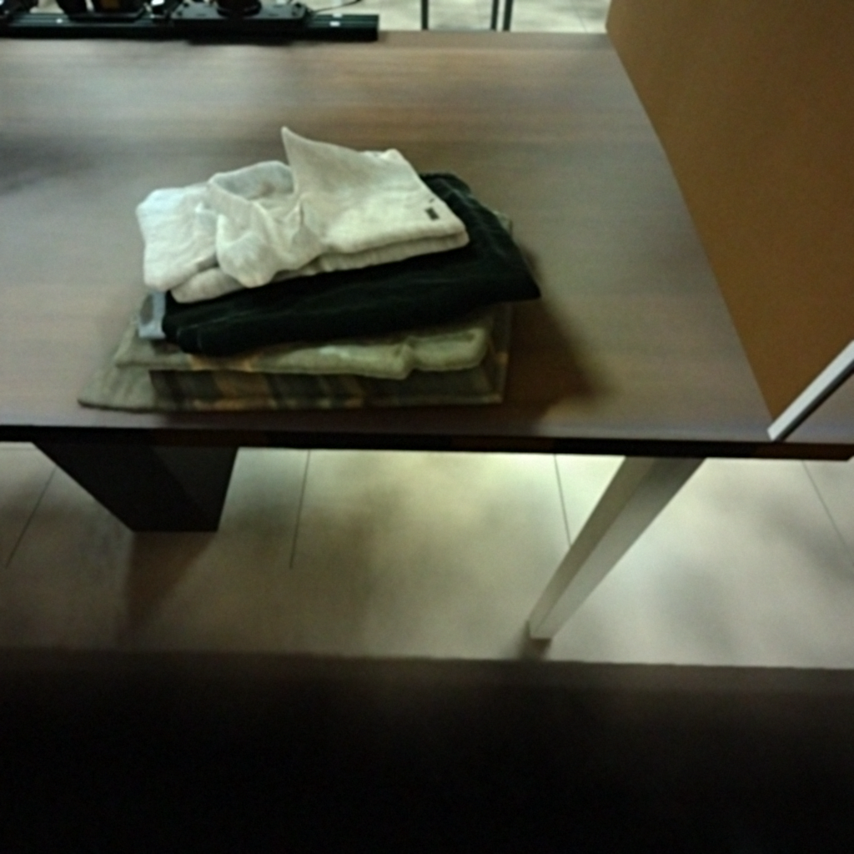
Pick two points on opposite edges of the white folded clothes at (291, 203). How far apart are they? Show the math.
Actual span ≈ 22.4 cm
Edge pixels: (141, 234), (418, 178)
Apparent span = √((418 − 141)² + (234 − 178)²) = 283 px
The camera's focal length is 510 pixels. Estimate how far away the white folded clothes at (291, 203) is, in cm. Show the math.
Depth = focal length × actual span ÷ apparent span = 510 × 22.4 ÷ 283 = 40.4 cm
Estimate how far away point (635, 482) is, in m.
0.497
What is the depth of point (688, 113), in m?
0.534
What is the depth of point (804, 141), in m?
0.349
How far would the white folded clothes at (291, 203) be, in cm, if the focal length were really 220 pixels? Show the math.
Depth = focal length × actual span ÷ apparent span = 220 × 22.4 ÷ 283 = 17.4 cm
